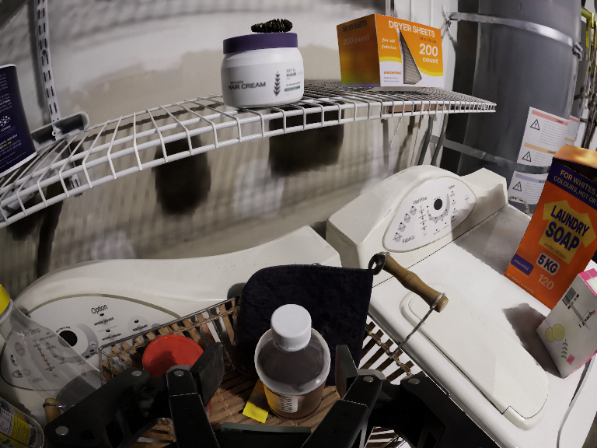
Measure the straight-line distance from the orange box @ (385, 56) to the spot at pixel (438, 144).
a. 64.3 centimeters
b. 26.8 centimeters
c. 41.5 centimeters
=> a. 64.3 centimeters
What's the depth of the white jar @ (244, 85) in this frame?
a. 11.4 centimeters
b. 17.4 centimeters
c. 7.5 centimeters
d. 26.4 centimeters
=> d. 26.4 centimeters
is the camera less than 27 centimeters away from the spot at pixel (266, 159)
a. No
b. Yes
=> a. No
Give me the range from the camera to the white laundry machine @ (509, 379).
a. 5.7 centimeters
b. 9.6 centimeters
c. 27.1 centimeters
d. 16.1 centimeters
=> c. 27.1 centimeters
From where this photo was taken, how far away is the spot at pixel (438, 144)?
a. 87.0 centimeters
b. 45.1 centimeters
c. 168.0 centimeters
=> a. 87.0 centimeters
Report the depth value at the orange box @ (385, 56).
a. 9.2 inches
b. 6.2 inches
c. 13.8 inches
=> c. 13.8 inches
